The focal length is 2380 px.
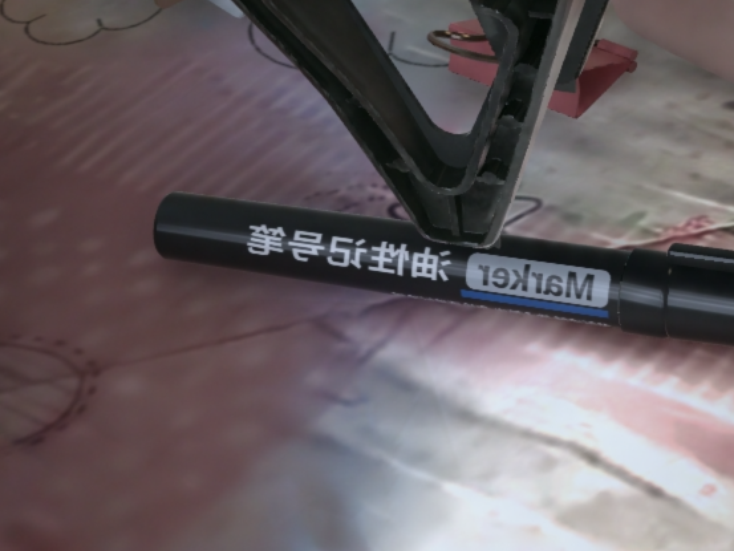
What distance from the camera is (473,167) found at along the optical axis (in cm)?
37.8

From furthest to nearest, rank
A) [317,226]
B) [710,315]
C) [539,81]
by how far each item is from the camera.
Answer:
[317,226] > [710,315] > [539,81]

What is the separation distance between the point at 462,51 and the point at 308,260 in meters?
0.055

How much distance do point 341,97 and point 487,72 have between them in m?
0.110

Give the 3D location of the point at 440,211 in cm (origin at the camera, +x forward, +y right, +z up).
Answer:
(39.5, 1.2, 1.1)

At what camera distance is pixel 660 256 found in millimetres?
415

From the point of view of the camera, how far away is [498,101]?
14.26 inches

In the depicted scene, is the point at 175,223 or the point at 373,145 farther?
the point at 175,223

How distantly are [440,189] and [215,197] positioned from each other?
2.93 inches

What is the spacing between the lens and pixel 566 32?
0.347 m

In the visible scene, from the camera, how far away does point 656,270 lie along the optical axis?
412 mm

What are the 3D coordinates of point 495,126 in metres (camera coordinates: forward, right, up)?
(0.376, 0.020, 0.023)

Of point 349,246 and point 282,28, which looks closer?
point 282,28

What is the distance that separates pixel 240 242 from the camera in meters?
0.440

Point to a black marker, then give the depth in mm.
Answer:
(438, 267), 426 mm

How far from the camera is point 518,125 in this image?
37.0 cm

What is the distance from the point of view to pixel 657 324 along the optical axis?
41.3 cm
